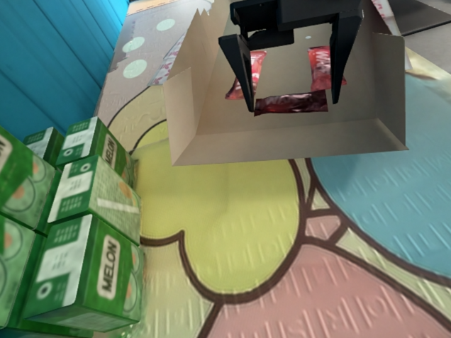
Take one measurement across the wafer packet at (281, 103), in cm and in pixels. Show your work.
True size ≈ 7.7 cm
Endpoints: (255, 105), (326, 100)
Size in pixels = sqrt((326 - 255)^2 + (105 - 100)^2) = 71 px
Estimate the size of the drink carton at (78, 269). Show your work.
True size ≈ 7.1 cm
Endpoints: (39, 263), (142, 281)
Size in pixels = sqrt((142 - 39)^2 + (281 - 263)^2) = 105 px
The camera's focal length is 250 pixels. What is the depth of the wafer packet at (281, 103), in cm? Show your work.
Depth = focal length * true size / size in pixels = 250 * 7.7 / 71 = 27.1 cm
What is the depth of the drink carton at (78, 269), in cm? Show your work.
Depth = focal length * true size / size in pixels = 250 * 7.1 / 105 = 16.9 cm
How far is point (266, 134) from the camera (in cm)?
25.5
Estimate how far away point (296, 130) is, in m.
0.25
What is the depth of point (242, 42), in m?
0.26
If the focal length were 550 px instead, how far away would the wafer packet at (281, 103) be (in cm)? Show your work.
Depth = focal length * true size / size in pixels = 550 * 7.7 / 71 = 59.6 cm
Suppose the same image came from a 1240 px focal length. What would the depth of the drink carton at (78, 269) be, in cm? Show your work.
Depth = focal length * true size / size in pixels = 1240 * 7.1 / 105 = 83.8 cm
